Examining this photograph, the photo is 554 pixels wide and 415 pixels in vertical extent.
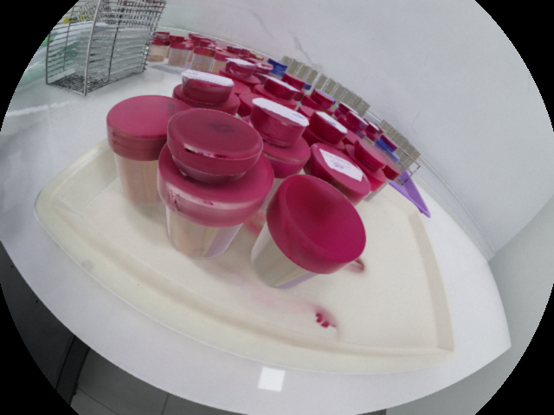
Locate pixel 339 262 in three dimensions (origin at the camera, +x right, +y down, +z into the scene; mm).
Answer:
(26, 23, 78)

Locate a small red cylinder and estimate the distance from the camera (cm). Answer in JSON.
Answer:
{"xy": [220, 137], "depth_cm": 6.7}

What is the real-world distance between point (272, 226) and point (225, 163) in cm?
3.7

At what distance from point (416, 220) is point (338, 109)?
0.24 meters

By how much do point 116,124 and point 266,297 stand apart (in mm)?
127

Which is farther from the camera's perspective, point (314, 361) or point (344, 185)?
point (344, 185)

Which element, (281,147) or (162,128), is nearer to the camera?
(162,128)

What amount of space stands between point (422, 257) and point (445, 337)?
0.415 feet

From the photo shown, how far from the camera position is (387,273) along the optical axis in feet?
0.58

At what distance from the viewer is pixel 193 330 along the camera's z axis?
6.6 cm

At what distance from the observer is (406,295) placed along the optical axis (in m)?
0.17

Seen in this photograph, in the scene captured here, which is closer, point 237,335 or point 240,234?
point 237,335

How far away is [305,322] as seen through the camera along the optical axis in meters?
0.11

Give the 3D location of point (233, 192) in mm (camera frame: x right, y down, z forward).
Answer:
(-17, -6, 74)

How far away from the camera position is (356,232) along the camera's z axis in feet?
0.31

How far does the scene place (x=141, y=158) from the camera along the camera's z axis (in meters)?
0.08

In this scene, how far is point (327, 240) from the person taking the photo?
8.2 centimetres

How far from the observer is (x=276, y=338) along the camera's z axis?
0.08 meters
